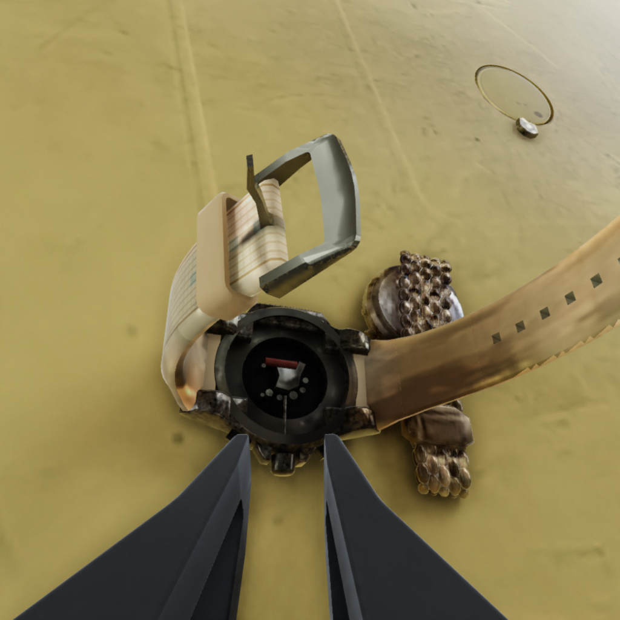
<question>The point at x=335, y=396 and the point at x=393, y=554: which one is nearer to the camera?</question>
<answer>Of the point at x=393, y=554 and the point at x=335, y=396, the one nearer the lens is the point at x=393, y=554.</answer>
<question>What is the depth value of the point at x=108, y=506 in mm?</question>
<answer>Measured from the camera, the point at x=108, y=506 is 118 millimeters away.</answer>
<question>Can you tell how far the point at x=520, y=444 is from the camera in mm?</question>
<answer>Looking through the camera, the point at x=520, y=444 is about 162 millimeters away.</answer>
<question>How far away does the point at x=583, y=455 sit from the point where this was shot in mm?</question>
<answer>In this image, the depth of the point at x=583, y=455 is roughly 167 millimeters.</answer>
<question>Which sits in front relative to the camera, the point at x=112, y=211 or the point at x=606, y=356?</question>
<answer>Measured from the camera, the closer of the point at x=112, y=211 and the point at x=606, y=356 is the point at x=112, y=211.</answer>
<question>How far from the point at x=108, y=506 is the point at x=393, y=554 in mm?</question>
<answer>Going straight from the point at x=393, y=554 to the point at x=108, y=506 covers 81 millimeters.</answer>
